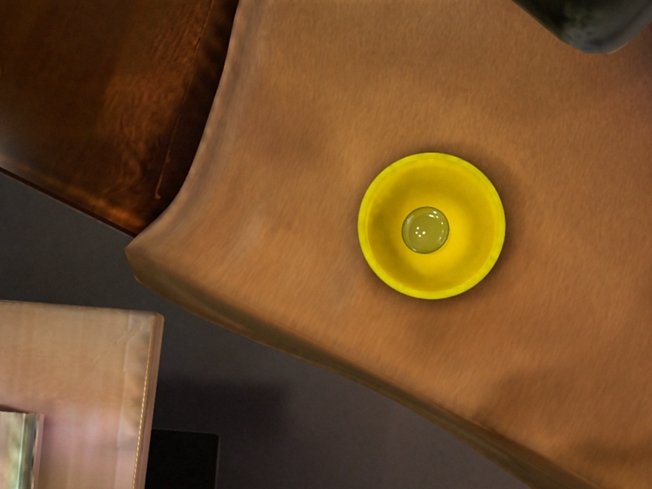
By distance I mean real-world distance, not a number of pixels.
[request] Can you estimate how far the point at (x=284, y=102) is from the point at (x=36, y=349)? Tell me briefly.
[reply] Around 16.6 centimeters.
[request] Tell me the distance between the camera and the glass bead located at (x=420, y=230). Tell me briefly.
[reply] Depth: 77.2 centimeters.
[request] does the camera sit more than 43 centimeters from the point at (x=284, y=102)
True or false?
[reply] True.
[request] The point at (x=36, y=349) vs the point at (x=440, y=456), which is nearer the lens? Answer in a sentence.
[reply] The point at (x=36, y=349) is the nearer one.
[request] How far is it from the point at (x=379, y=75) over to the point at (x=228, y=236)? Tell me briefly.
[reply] ~9.4 centimeters
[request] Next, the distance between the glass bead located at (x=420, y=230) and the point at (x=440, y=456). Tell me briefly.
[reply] About 78.2 centimeters apart.
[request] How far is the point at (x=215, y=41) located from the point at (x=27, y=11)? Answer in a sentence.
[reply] My estimate is 8.4 centimeters.
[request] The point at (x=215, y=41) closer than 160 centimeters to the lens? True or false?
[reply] True.
